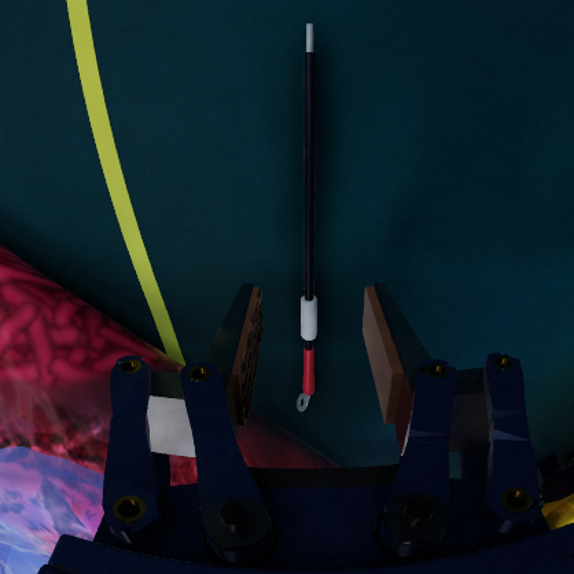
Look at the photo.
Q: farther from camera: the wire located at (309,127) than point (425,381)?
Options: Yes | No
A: Yes
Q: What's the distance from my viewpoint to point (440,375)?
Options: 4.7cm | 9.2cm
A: 9.2cm
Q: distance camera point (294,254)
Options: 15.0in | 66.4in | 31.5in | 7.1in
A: 7.1in
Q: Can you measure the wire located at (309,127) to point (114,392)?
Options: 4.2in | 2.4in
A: 4.2in
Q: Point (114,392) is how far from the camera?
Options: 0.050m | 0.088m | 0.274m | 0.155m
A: 0.088m
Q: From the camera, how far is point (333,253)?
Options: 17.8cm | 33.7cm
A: 17.8cm
